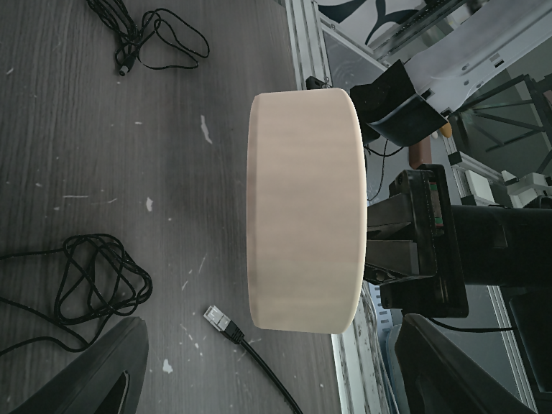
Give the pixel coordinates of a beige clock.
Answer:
(330, 213)

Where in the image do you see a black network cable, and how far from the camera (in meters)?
(236, 338), 0.291 meters

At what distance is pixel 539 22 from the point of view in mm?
282

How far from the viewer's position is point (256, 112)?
12.2 cm

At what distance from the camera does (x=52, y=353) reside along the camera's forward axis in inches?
8.52

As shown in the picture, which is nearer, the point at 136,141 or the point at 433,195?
the point at 433,195

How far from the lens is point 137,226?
278 mm

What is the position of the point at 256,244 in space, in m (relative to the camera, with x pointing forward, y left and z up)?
(0.108, 0.006, -0.012)

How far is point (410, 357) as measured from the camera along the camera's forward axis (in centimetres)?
8.9

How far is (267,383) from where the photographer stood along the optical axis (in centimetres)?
30.9

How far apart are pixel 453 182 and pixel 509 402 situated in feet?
2.698

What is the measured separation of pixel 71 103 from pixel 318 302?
0.905 ft

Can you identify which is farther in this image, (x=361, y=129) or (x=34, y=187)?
(x=361, y=129)

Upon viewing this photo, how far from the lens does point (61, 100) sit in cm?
27.0

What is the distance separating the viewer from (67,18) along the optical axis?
0.295 meters

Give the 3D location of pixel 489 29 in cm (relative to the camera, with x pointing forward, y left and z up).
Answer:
(30.0, -19.9, 16.6)

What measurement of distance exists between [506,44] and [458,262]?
0.232 m
